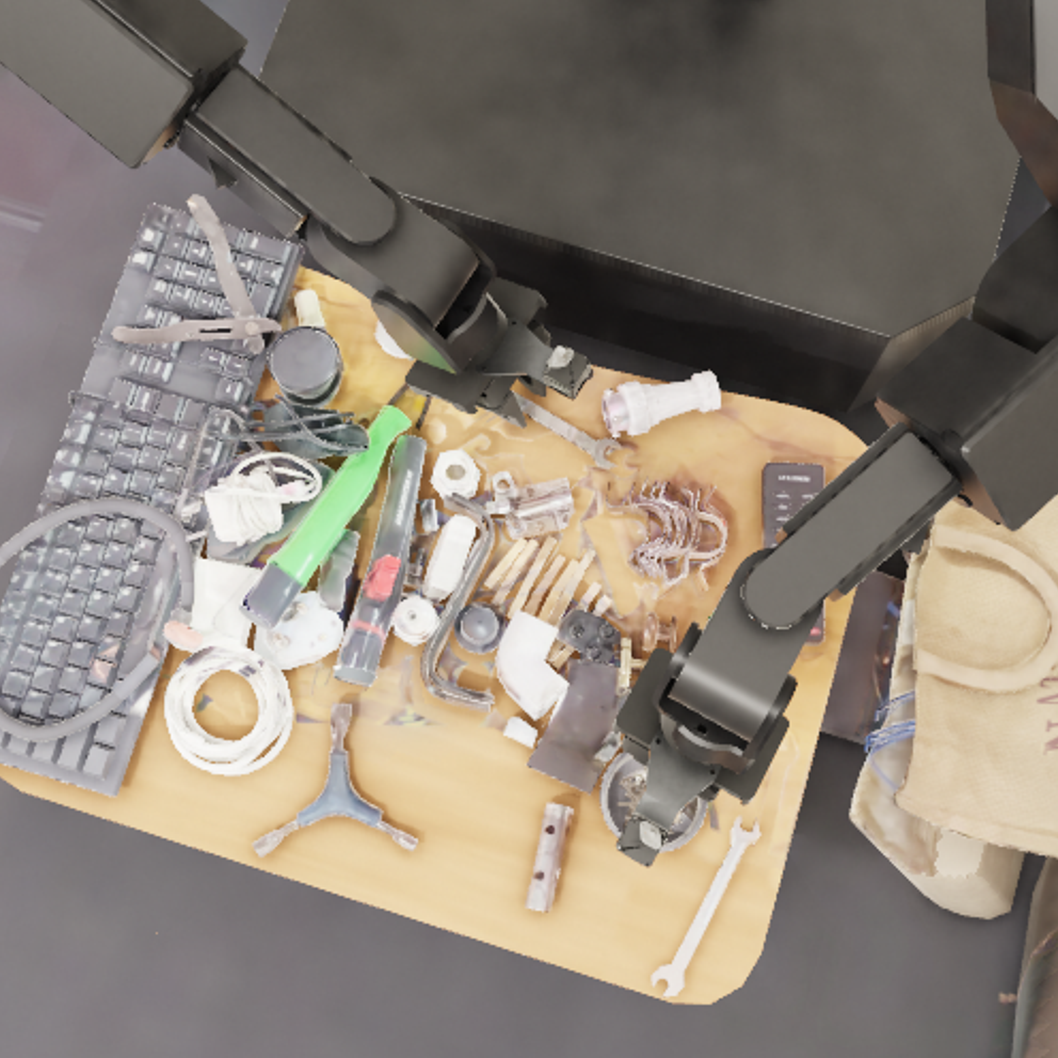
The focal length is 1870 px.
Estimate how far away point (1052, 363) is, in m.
1.115
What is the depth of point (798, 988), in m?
1.537
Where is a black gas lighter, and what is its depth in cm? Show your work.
Pixel: (382, 562)
Endpoints: (354, 684), (420, 437)
Size in pixels = √((420 - 354)² + (684 - 437)²) = 256 px
Real size ≈ 19.0 cm
Depth = focal length · real size / size in pixels = 1870 · 19.0 / 256 = 138.8 cm
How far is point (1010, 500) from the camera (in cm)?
113.3
